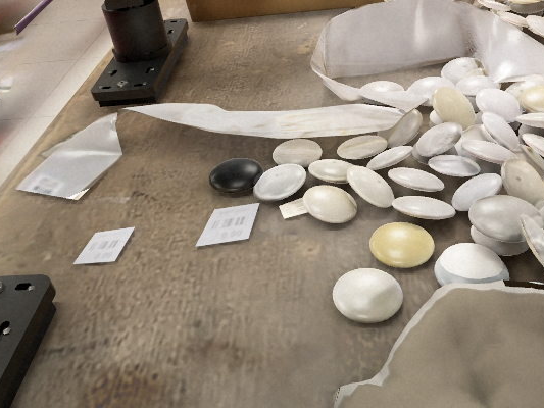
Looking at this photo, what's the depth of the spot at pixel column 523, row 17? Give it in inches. 22.8 in.
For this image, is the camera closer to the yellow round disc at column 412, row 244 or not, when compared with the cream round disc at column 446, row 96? Yes.
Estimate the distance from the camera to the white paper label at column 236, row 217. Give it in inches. 15.4 in.
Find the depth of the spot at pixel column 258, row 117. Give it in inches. 19.2 in.
